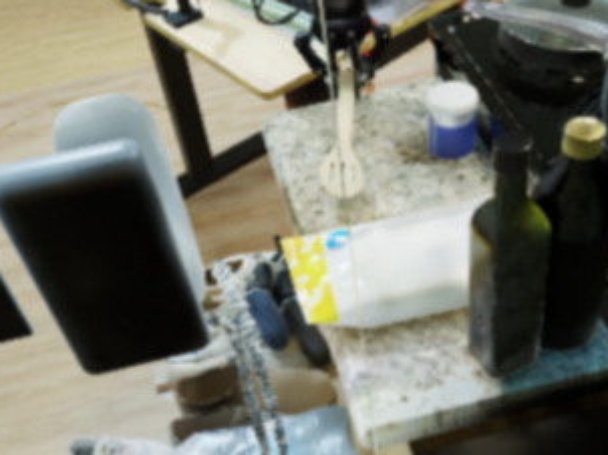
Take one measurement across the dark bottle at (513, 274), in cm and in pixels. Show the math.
True span ≈ 7.1 cm
Edges: (469, 274), (547, 275)
Span in the image = √((547 - 469)² + (275 - 274)²) = 78 px
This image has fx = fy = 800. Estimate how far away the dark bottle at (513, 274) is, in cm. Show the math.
Distance = focal length · true span / span in the image = 800 · 7.1 / 78 = 72.8 cm
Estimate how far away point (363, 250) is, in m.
0.905
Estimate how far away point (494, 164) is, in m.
0.662
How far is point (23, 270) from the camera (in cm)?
233.9
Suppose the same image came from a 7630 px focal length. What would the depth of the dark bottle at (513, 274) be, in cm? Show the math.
Distance = focal length · true span / span in the image = 7630 · 7.1 / 78 = 694.5 cm
